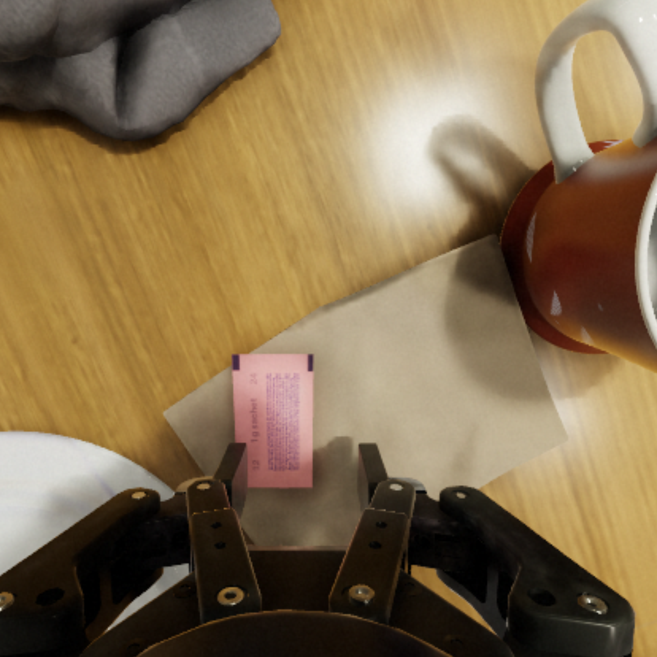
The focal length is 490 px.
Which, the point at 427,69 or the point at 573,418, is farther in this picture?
the point at 573,418

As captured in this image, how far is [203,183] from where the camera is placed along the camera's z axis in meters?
0.203

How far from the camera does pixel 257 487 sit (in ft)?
0.723

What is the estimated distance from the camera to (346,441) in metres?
0.221

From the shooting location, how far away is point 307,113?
0.202 m

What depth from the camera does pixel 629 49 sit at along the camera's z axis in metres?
0.125

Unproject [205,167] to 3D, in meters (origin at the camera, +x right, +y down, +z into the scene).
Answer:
(-0.051, -0.067, 0.202)

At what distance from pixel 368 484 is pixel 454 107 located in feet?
0.507

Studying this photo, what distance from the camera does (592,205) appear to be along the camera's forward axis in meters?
0.153

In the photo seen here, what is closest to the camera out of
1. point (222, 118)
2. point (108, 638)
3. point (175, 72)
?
point (108, 638)

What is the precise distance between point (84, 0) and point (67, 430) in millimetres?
165

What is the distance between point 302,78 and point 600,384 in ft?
0.614

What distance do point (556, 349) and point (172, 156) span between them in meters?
0.186

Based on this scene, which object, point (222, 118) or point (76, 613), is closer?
point (76, 613)

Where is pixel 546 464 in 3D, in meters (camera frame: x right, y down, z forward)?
(0.101, 0.063, 0.233)

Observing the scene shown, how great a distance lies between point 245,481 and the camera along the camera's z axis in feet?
0.620

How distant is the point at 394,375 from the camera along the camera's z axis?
218mm
